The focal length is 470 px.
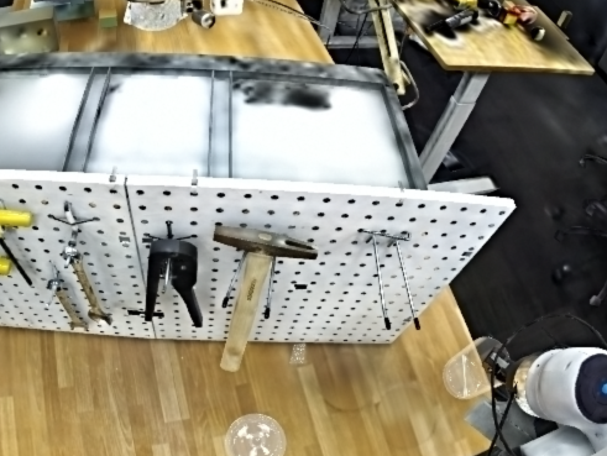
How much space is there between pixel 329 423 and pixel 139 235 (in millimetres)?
446

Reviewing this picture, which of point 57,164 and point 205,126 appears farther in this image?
point 205,126

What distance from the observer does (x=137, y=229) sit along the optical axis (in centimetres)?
47.0

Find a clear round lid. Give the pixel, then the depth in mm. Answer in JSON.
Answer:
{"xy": [251, 450], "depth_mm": 653}

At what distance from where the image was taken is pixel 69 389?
0.655 m

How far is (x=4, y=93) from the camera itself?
466mm

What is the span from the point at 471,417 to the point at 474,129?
2068 millimetres

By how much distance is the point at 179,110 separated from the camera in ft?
1.628

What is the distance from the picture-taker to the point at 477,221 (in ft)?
1.656

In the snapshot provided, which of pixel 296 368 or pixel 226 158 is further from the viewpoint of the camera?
pixel 296 368

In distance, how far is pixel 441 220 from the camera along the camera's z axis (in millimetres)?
499

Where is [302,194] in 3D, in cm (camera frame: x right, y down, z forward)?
(-0.1, -3.1, 44.3)

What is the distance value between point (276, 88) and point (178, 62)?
0.121 meters

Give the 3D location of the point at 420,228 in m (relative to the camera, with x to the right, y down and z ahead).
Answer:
(0.129, 0.001, 0.509)

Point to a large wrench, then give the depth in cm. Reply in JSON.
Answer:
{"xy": [78, 258], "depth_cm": 44.0}

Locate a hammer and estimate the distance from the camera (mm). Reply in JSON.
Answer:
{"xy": [267, 244], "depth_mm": 468}

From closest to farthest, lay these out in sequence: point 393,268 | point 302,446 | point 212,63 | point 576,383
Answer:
1. point 576,383
2. point 212,63
3. point 393,268
4. point 302,446

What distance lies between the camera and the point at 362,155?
0.509m

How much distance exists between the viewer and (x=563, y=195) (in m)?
2.231

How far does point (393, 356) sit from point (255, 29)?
95.3cm
